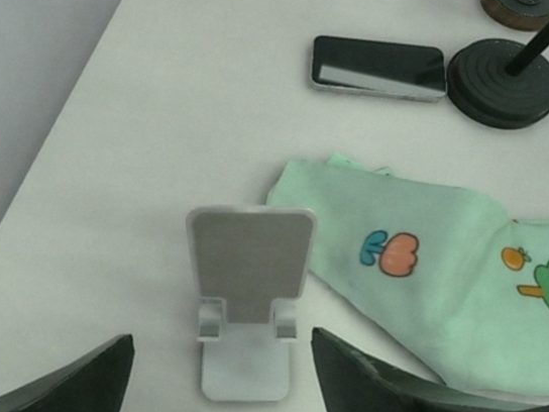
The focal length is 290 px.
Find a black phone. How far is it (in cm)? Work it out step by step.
Position in the image: (346, 64)
Endpoints: (310, 61), (446, 76)
Apparent span = √((446 - 310)² + (76 - 61)²) = 137 px
True span ≈ 14.8 cm
Depth = focal length · true span / apparent span = 290 · 14.8 / 137 = 31.3 cm
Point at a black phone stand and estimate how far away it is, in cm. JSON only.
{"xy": [509, 74], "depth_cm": 30.1}
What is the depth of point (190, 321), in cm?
24.3
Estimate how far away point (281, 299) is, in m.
0.181
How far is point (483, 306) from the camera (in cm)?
23.7
